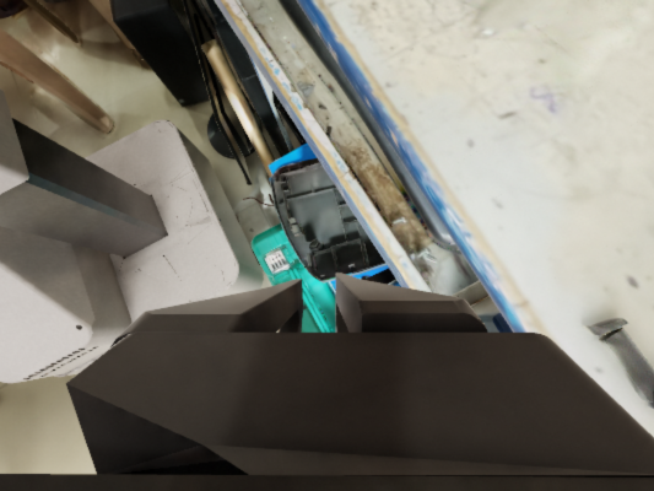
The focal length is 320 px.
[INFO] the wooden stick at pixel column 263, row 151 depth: 866 mm
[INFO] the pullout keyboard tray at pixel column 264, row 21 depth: 283 mm
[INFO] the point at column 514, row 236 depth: 128 mm
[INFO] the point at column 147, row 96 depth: 1169 mm
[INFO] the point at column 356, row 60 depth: 154 mm
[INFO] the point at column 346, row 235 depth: 622 mm
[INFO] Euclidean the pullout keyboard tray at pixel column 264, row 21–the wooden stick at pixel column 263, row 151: 597 mm
